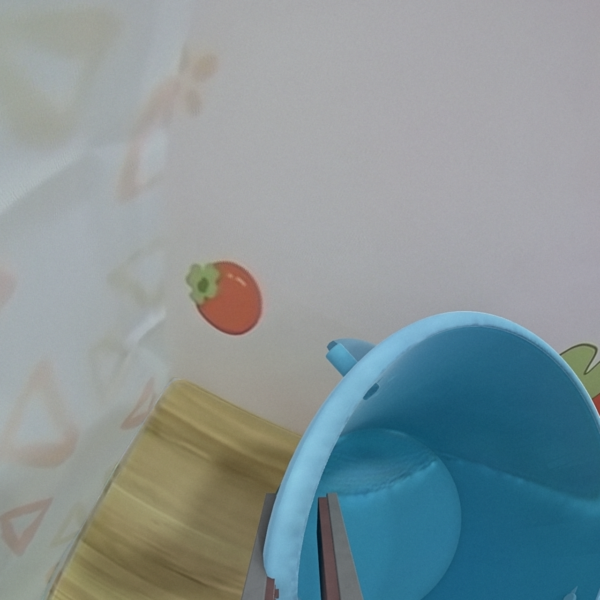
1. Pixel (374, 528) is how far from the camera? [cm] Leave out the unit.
17.3
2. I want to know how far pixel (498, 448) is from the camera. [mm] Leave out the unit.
171
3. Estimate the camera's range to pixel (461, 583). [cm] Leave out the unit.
13.3
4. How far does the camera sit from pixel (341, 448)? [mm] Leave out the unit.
206
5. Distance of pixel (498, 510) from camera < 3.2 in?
no
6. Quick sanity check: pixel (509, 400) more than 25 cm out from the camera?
no
